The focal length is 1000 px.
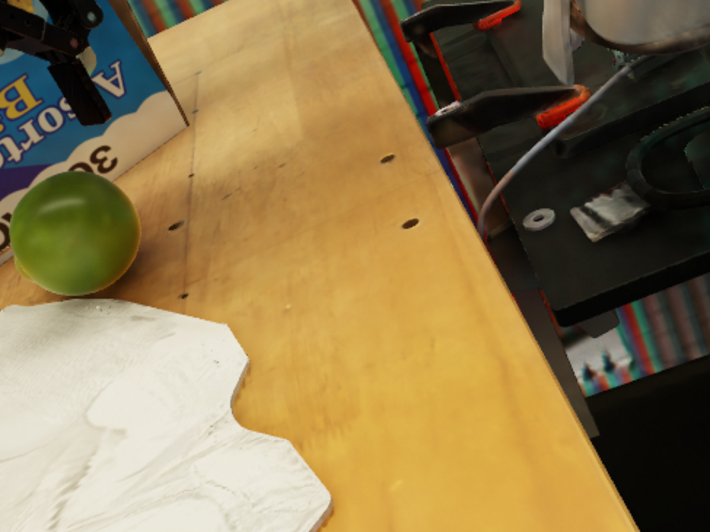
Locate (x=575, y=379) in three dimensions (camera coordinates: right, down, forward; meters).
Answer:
(0.170, 0.088, 0.769)

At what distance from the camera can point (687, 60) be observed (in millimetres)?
646

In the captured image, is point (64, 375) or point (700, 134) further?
point (700, 134)

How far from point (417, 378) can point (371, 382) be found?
2.0 cm

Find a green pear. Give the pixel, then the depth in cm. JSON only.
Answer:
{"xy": [51, 232], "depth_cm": 50.3}

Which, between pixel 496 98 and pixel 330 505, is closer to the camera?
pixel 330 505

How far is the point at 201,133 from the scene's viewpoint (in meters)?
0.700

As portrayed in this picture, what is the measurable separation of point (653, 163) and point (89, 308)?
32.9 cm

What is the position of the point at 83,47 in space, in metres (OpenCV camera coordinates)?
(-0.144, -0.117, 0.533)

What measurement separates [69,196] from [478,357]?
253 millimetres

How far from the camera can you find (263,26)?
0.878 metres

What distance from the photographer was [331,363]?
1.284 feet

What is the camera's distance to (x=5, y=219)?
64.2cm

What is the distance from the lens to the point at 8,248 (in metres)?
0.644

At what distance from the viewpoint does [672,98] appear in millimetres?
615

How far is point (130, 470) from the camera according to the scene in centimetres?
38.0

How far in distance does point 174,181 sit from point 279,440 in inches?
12.54

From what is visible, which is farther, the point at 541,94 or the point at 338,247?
the point at 541,94
